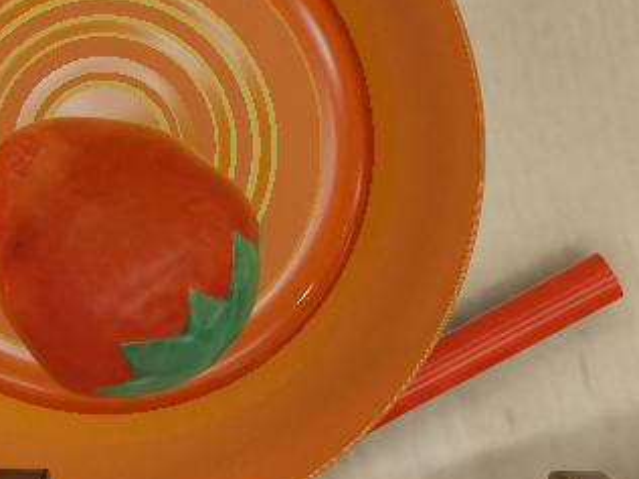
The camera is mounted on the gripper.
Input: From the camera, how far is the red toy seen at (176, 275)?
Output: That's 234 millimeters.
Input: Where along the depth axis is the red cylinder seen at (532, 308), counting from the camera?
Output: 277 millimeters or so.
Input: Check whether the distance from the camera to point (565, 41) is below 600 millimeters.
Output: Yes
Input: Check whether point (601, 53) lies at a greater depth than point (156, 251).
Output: Yes
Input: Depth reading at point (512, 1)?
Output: Roughly 281 millimeters from the viewpoint.
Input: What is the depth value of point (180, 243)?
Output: Looks like 234 millimeters.
